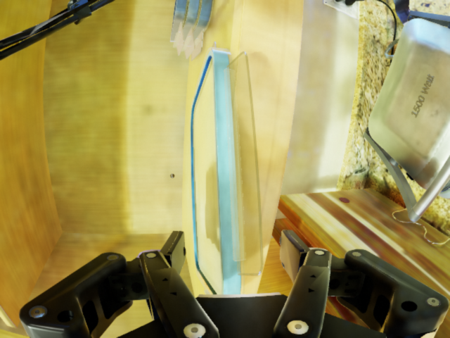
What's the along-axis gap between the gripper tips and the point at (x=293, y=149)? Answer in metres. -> approximately 0.364 metres
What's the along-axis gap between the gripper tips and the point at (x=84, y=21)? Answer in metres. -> approximately 0.175 metres
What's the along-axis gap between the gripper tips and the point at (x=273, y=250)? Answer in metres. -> approximately 0.368 metres
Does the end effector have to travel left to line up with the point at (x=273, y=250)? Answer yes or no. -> no
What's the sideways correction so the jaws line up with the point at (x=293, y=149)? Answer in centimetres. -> right by 15.1 centimetres
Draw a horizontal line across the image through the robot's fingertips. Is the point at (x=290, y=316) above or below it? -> below
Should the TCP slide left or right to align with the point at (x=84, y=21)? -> left
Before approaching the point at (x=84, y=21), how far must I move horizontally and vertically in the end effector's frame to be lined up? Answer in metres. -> left by 0.258 metres / up by 0.301 metres
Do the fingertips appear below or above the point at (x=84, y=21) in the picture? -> below
